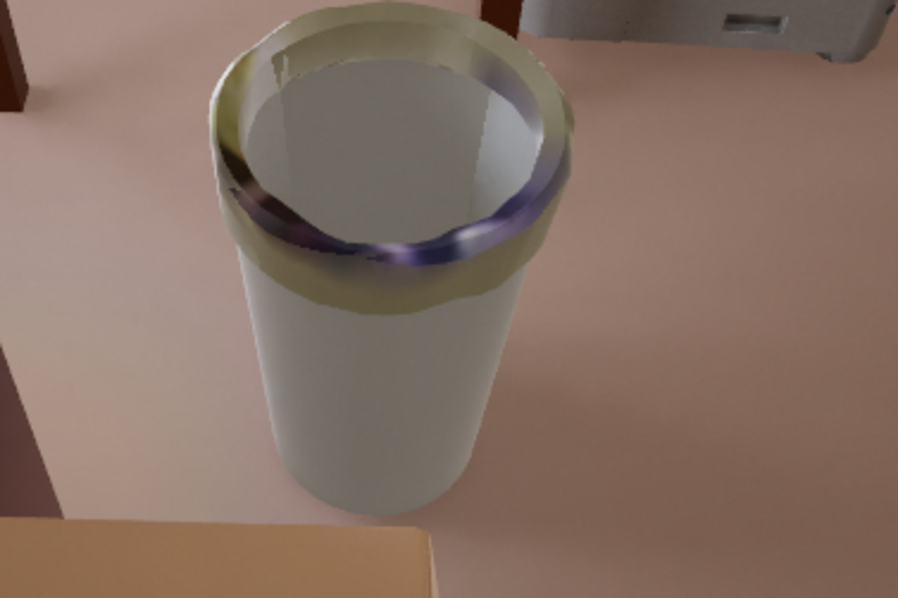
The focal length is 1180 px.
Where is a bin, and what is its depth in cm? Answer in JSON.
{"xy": [398, 196], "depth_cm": 119.1}
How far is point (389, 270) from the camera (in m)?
0.854
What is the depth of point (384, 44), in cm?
104.0
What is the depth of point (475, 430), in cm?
117.5
